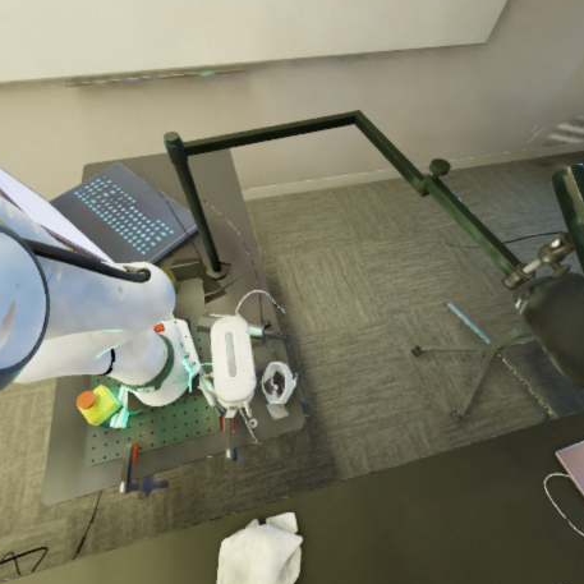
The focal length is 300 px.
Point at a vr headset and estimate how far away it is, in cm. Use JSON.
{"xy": [238, 380], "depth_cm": 56.5}
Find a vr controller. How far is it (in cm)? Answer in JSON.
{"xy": [274, 386], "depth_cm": 67.7}
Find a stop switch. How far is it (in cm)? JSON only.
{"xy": [100, 410], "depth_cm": 65.2}
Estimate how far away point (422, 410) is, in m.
1.602
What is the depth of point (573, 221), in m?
0.354
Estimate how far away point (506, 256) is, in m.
0.445
